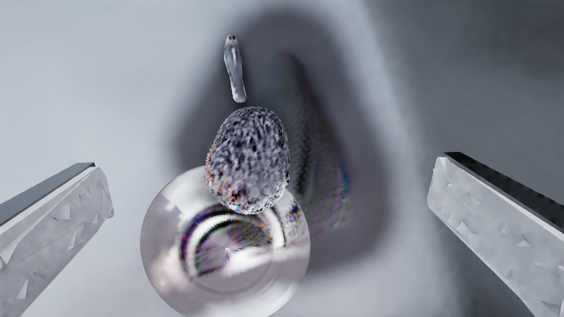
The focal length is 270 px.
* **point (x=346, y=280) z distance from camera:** 0.234 metres
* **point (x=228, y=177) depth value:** 0.184 metres
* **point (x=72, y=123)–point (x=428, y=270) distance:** 0.314 metres
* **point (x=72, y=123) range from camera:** 0.217 metres
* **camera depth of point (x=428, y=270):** 0.231 metres
